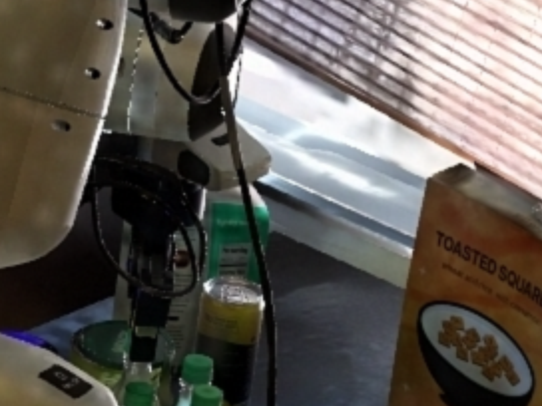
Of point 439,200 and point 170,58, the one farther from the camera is point 439,200.
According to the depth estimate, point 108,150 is 2.18 m from the camera.
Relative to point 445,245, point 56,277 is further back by 1.44 m.
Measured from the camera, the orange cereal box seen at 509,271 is 2.34 m away.
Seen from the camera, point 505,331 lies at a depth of 2.35 m.
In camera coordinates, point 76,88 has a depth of 1.57 m.
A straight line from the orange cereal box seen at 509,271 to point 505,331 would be 0.05 m long.
